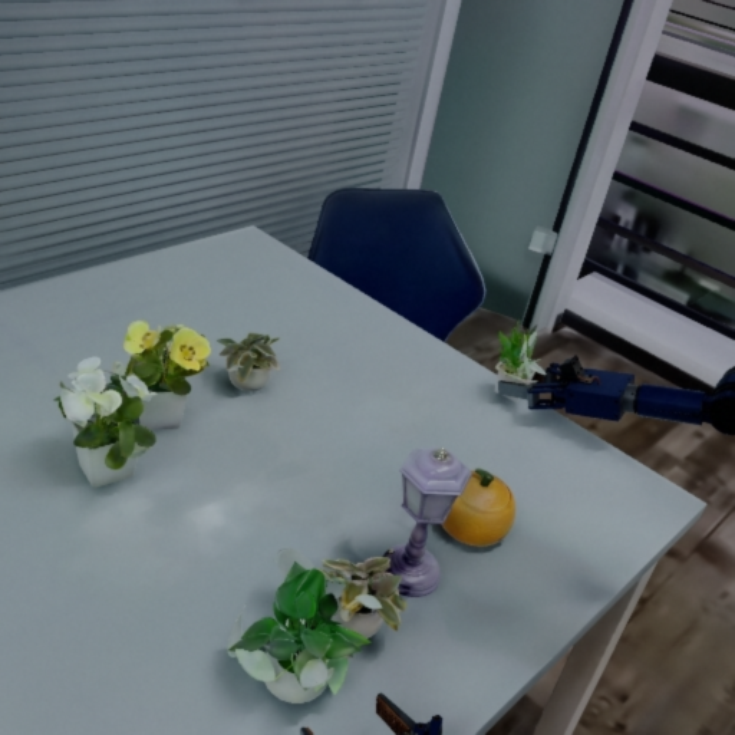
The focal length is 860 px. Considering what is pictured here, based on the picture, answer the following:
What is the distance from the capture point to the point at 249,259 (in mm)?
1638

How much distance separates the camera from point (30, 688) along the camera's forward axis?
83.2 centimetres

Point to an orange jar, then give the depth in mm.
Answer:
(474, 526), 1063 mm

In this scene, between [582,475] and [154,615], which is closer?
[154,615]

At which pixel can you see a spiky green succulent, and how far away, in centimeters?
(518,353), 131.9 centimeters

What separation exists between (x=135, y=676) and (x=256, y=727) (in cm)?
13.2

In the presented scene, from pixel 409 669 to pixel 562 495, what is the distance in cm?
39.2

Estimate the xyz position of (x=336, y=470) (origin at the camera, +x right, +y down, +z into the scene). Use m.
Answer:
(-0.042, 0.140, 1.173)

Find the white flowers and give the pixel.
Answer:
(101, 439)

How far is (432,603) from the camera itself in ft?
3.295

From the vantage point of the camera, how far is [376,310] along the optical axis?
1555mm

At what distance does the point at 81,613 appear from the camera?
0.912 meters

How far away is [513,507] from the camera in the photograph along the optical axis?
3.559ft

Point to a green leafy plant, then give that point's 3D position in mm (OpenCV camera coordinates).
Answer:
[322, 645], at (-44, 267, 829)

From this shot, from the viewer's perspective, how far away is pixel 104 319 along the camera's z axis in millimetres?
1384

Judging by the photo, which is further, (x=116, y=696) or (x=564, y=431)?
(x=564, y=431)

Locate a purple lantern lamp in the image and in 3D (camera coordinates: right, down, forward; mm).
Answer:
(428, 467), at (66, 107, 926)

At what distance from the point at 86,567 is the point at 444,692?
416 millimetres

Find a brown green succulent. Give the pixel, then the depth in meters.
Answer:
[254, 361], 1.252 meters

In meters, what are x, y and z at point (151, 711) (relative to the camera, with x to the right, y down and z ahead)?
(-0.209, 0.333, 0.833)

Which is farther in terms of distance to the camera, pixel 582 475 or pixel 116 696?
pixel 582 475

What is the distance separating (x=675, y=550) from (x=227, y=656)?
1.706 metres

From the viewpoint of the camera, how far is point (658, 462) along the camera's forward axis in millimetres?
2608
